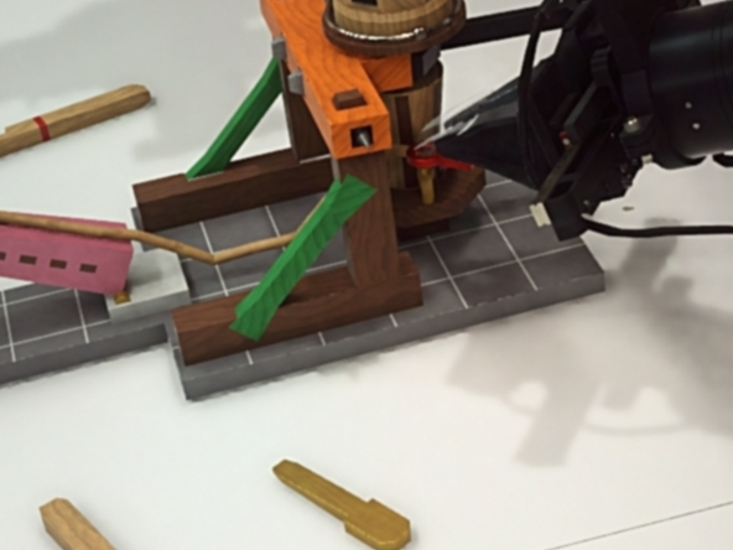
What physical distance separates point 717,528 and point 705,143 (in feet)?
0.480

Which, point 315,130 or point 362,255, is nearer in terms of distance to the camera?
point 362,255

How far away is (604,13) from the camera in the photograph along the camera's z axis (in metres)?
0.642

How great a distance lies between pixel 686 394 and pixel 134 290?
248 mm

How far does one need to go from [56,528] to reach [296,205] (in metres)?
0.225

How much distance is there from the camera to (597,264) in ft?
2.487

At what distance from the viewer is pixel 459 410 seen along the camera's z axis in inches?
27.86

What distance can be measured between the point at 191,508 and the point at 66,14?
18.19 inches

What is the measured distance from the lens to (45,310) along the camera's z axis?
0.780 m

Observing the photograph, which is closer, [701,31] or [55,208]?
[701,31]

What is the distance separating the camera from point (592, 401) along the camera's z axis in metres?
0.702

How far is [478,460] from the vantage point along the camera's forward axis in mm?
681

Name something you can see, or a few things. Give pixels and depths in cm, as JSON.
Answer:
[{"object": "wooden peg", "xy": [369, 524], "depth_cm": 65.0}, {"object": "brace", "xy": [266, 93], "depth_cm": 80.8}]

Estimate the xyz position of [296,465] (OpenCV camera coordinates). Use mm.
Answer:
(-28, 76, 684)

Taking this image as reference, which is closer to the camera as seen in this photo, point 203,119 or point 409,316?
point 409,316

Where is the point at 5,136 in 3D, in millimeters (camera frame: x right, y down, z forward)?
(-189, -72, 917)

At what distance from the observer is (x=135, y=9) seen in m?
1.047

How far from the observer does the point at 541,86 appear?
0.665m
